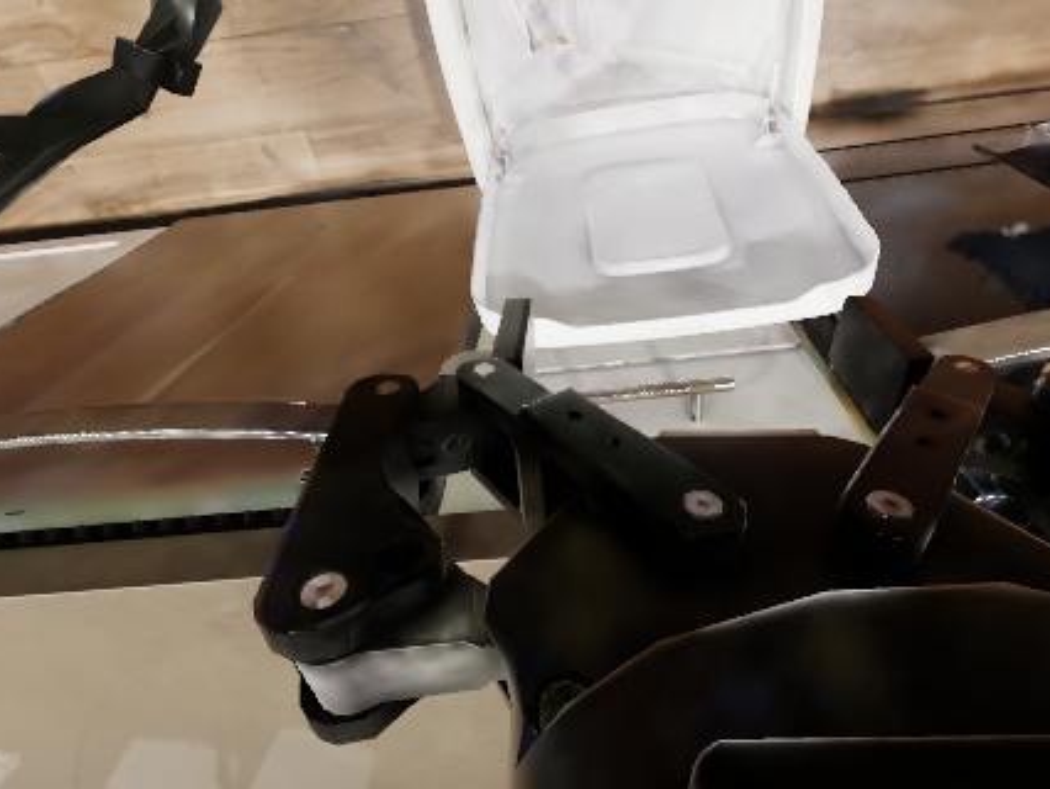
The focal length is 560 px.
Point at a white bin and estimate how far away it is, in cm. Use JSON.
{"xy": [619, 188], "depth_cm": 47.8}
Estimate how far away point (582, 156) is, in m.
0.531
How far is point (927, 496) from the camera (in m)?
0.078
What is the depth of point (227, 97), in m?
0.993
